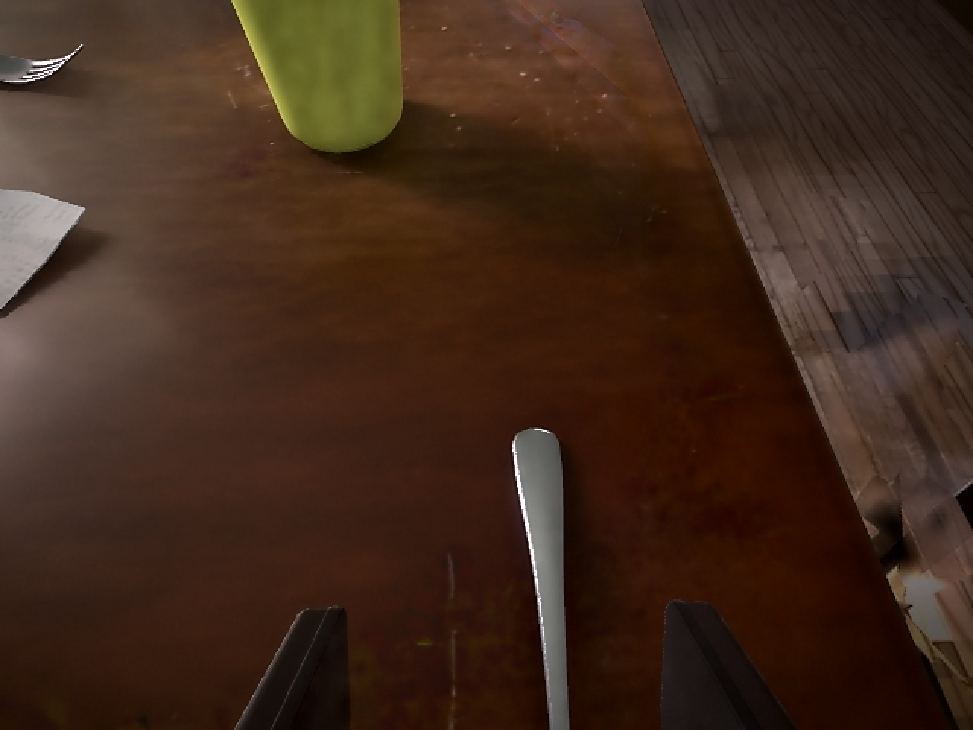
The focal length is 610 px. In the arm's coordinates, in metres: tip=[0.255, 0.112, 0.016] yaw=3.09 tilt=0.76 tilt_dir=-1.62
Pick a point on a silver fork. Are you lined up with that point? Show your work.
Silver fork: at (17, 67)
Spot straight below the gripper: (496, 717)
Gap right in the image ~ -0.268 m
Gap up in the image ~ 0.316 m
Image right, in the arm's axes = (cos(yaw), sin(yaw)) = (cos(3.09), sin(3.09)) = (-0.999, 0.052)
Image up, in the arm's axes = (-sin(yaw), cos(yaw)) = (-0.052, -0.999)
Move = gap right * image right + gap up * image up = -0.268 * (-0.999, 0.052) + 0.316 * (-0.052, -0.999) = (0.251, -0.330) m
Goal = tip + move = (0.255, 0.112) + (0.251, -0.330) = (0.506, -0.218) m
Distance to move = sqrt(0.251**2 + (-0.330)**2) = 0.415 m
Lined up (within 0.02 m)? 0.415 >= 0.02, so no
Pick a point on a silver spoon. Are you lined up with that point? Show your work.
Silver spoon: at (545, 498)
Spot straight below the gripper: (496, 717)
Gap right in the image ~ 0.016 m
Gap up in the image ~ 0.059 m
Image right, in the arm's axes = (cos(yaw), sin(yaw)) = (cos(3.09), sin(3.09)) = (-0.999, 0.052)
Image up, in the arm's axes = (-sin(yaw), cos(yaw)) = (-0.052, -0.999)
Move = gap right * image right + gap up * image up = 0.016 * (-0.999, 0.052) + 0.059 * (-0.052, -0.999) = (-0.019, -0.058) m
Goal = tip + move = (0.255, 0.112) + (-0.019, -0.058) = (0.236, 0.054) m
Distance to move = sqrt((-0.019)**2 + (-0.058)**2) = 0.061 m
Lined up (within 0.02 m)? 0.061 >= 0.02, so no
